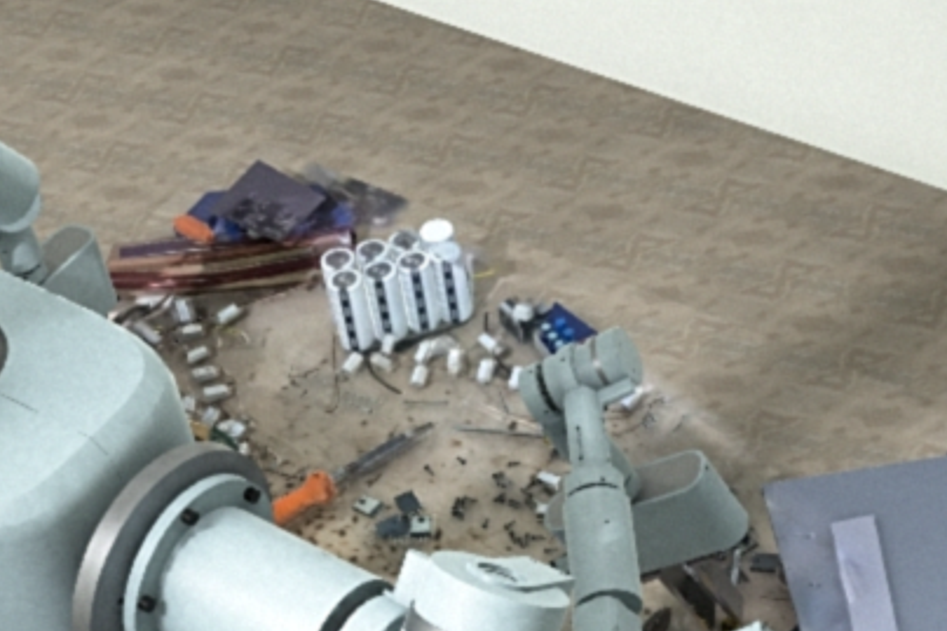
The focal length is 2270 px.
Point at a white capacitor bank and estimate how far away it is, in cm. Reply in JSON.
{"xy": [366, 303], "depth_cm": 236.0}
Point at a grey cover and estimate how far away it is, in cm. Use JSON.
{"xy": [868, 545], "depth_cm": 194.8}
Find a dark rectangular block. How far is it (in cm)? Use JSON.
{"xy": [261, 188], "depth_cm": 252.2}
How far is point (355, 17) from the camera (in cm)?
278.9
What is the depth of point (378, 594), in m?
1.353
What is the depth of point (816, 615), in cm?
191.4
